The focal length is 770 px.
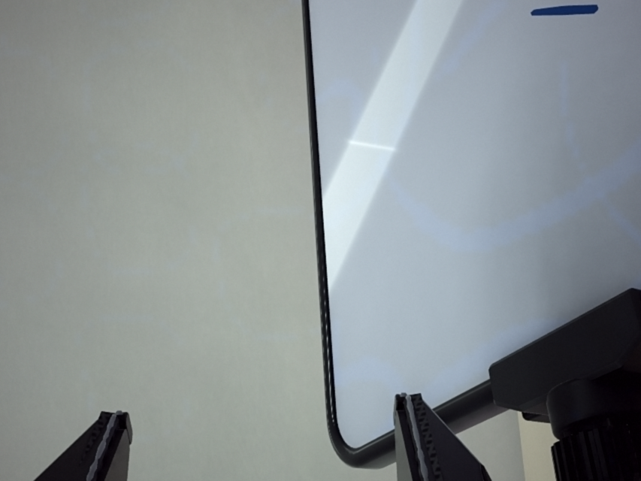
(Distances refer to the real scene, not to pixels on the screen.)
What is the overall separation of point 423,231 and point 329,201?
4.9 cm

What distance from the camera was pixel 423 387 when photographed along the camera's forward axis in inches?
6.00

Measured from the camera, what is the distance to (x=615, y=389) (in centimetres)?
11.1

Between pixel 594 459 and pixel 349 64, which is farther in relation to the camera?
pixel 349 64

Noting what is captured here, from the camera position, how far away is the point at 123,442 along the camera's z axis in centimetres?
10.6

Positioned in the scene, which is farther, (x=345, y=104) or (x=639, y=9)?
(x=345, y=104)

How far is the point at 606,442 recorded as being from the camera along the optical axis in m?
0.11

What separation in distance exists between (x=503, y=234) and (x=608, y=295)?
0.03 metres

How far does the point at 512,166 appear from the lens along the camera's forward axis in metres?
0.14

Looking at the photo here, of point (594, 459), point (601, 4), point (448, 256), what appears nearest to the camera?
point (594, 459)

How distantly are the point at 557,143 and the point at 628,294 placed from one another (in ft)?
0.11

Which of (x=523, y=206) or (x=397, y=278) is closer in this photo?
(x=523, y=206)

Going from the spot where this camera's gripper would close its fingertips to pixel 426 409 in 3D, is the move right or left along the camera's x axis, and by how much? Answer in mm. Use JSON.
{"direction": "right", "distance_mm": 23}

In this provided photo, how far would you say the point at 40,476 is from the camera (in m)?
0.09

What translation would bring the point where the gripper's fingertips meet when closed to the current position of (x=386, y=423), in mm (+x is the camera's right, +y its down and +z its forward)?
(22, 15, 52)

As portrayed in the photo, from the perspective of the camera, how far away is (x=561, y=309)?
12.3 cm

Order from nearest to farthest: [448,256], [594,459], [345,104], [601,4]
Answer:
[594,459] → [601,4] → [448,256] → [345,104]

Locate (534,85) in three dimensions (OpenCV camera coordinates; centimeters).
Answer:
(3.8, -2.8, 13.9)

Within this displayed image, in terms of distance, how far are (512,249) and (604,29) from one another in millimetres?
39

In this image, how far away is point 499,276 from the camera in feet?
0.45

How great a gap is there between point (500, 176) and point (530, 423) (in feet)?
2.02

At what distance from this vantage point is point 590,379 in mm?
112

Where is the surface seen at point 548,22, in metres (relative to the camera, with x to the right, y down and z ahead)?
(0.041, -0.039, 0.139)

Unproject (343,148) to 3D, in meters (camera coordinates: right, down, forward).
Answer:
(0.006, -0.025, 0.206)

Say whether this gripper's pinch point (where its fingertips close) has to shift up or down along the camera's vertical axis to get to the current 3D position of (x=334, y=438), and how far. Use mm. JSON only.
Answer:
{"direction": "down", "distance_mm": 22}

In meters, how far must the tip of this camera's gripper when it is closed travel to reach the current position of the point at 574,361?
0.05
